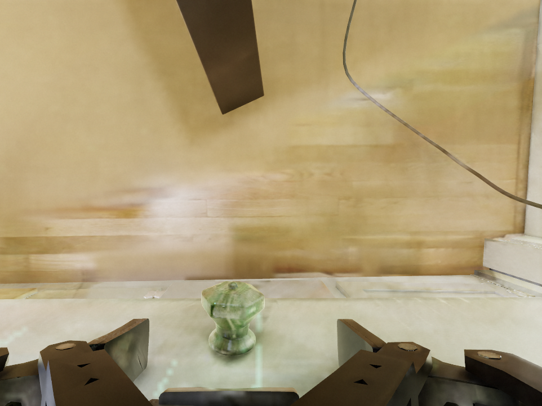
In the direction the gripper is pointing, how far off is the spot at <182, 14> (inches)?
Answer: 7.2 inches.
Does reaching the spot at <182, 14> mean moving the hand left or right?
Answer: Left.
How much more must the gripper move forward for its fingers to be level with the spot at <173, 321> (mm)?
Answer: 27 millimeters.
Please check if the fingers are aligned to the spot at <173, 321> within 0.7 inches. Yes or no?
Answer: No.
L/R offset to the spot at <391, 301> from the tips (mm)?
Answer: Right by 102 millimeters.
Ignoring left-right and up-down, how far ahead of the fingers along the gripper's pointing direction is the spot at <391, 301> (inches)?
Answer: 2.2 inches.
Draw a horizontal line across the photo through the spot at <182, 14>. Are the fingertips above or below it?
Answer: Below.
